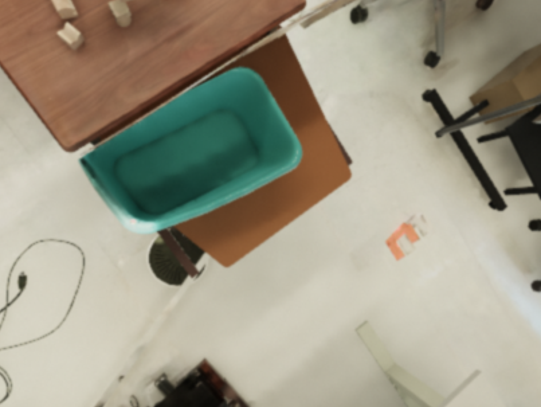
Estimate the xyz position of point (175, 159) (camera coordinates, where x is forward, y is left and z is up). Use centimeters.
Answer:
(90.7, 23.1, 10.5)

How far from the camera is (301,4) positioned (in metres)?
0.848

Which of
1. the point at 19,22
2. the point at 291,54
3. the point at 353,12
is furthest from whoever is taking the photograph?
the point at 353,12

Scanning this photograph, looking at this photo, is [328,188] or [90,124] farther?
[328,188]

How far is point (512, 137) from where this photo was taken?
1625mm

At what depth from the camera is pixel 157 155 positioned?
0.898 m

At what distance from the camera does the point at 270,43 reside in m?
0.974

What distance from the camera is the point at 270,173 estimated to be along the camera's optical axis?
0.792m

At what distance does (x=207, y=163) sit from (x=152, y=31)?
299 millimetres

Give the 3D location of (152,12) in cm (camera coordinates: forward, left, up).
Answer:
(77.6, 23.9, 38.0)

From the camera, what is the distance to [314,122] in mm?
994

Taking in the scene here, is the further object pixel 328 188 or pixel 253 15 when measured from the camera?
pixel 328 188

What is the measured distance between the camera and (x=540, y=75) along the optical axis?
160.4 centimetres

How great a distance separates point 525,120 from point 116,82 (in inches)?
64.68

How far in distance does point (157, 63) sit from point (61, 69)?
181mm

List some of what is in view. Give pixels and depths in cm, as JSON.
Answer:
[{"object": "teal tub", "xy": [156, 184], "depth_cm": 89.7}]

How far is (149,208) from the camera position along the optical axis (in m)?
0.893

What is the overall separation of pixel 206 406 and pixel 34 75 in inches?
49.12
